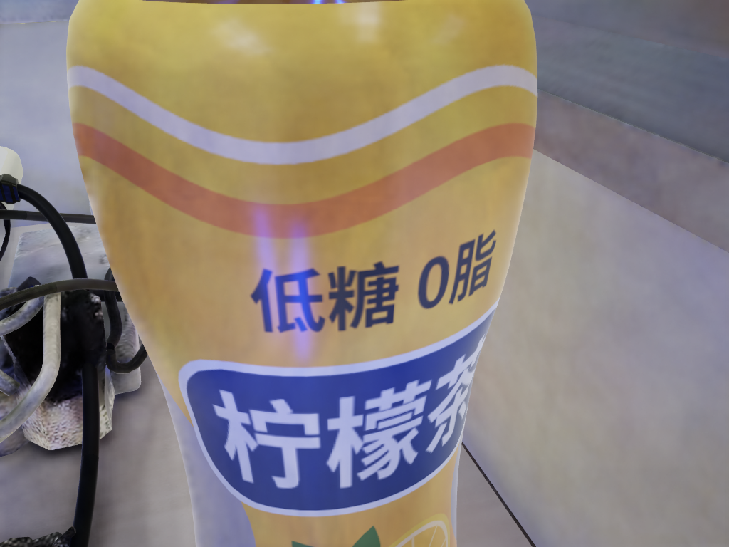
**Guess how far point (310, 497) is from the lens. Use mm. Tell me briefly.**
Point (310, 497) has a depth from the camera of 107 millimetres.

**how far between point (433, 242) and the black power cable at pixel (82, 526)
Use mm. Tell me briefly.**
From point (433, 242) to the black power cable at pixel (82, 526) it is 194 millimetres.

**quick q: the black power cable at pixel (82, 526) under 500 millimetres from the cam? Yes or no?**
yes

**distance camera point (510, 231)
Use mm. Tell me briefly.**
The z-distance from the camera to point (510, 231) is 98 millimetres.

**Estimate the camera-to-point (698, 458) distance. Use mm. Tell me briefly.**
Looking through the camera, point (698, 458) is about 156 millimetres away.

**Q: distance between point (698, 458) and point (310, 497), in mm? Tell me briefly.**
In the real scene, point (698, 458) and point (310, 497) are separated by 97 millimetres, point to point.

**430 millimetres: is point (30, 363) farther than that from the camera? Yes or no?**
no

